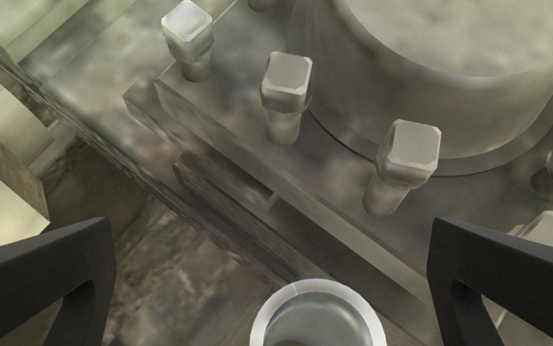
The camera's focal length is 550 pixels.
Pixel (486, 178) and pixel (54, 293) differ in depth, and the closer of them is pixel (54, 293).
A straight line from pixel (286, 184) to pixel (286, 176) would be 0.6 cm long.
The tube at (337, 306) appears at a camera distance of 19.6 cm.
